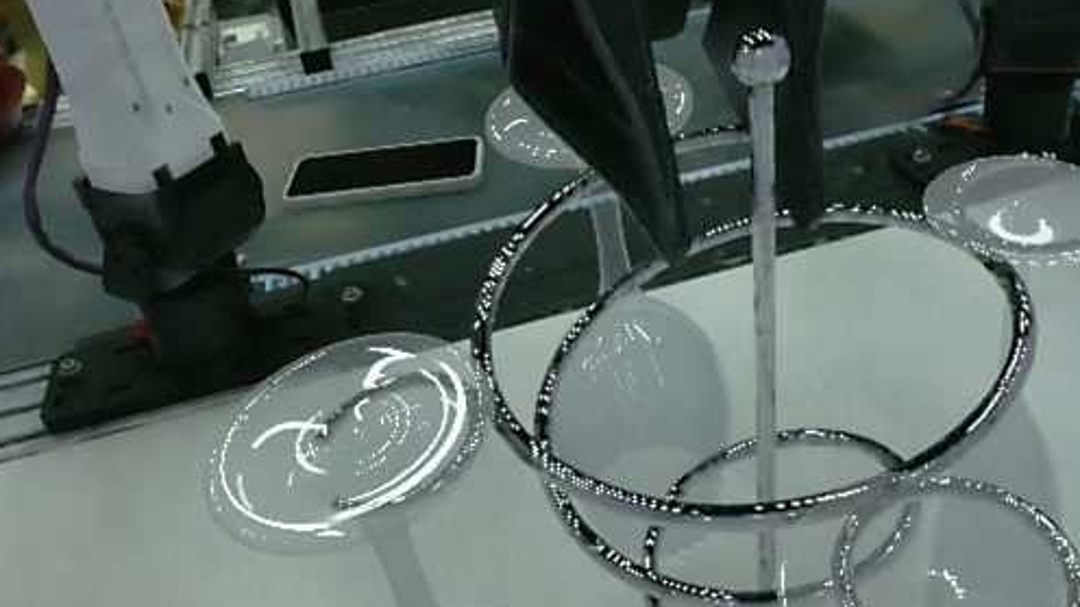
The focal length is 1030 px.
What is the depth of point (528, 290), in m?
0.71
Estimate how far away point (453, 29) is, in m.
1.18
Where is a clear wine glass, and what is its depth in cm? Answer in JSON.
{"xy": [382, 407], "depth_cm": 25.9}
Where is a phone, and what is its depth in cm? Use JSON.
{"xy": [353, 175], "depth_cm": 85.9}
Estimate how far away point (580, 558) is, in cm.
50.5
